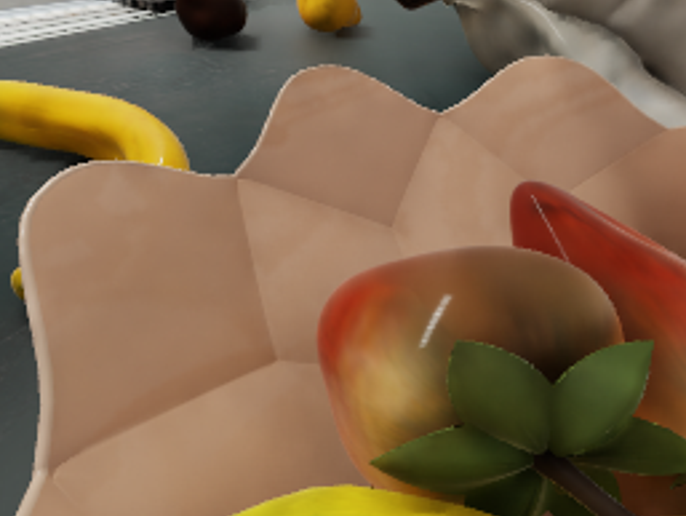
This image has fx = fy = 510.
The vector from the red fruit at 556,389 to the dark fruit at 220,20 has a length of 46.5 cm.
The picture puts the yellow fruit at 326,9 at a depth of 49.0 cm.
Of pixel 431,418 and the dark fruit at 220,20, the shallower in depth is pixel 431,418.
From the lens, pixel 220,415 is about 10.2 cm away.
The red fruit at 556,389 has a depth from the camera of 6.6 cm.
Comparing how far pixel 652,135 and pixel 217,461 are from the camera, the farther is pixel 652,135.
